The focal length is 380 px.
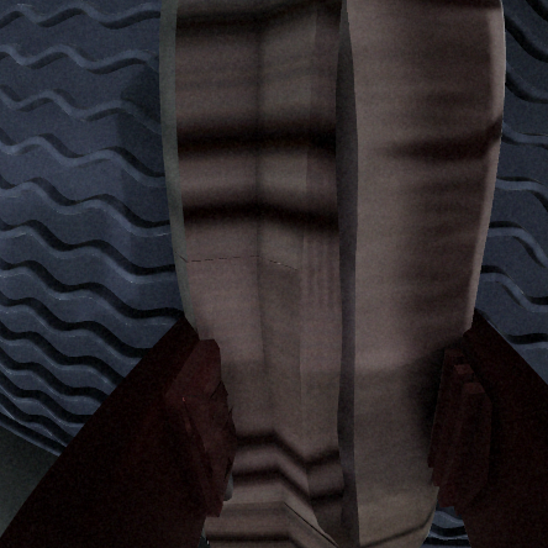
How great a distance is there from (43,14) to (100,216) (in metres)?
0.064

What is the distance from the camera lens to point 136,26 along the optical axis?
0.249 ft

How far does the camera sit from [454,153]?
3.5 cm

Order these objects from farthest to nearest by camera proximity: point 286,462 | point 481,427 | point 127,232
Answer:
point 127,232 → point 286,462 → point 481,427

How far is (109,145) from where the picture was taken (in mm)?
86

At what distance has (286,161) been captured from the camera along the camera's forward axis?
3.9 centimetres

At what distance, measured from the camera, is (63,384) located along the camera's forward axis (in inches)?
4.38

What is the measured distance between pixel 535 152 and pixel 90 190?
0.363ft

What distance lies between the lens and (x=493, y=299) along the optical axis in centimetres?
8.4

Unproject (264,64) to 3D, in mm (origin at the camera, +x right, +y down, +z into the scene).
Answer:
(-2, -24, 39)

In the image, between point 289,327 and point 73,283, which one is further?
point 73,283

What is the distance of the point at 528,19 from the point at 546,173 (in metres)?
0.040

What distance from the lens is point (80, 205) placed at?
0.087m

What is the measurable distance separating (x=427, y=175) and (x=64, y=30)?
0.336 feet

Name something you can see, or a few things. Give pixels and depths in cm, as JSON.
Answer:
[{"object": "plaid cloth", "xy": [312, 222], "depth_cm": 3.9}]

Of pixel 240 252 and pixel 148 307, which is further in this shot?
pixel 148 307

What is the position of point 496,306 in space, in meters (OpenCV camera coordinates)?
(0.057, 0.008, 0.084)

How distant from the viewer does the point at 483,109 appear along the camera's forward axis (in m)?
0.033
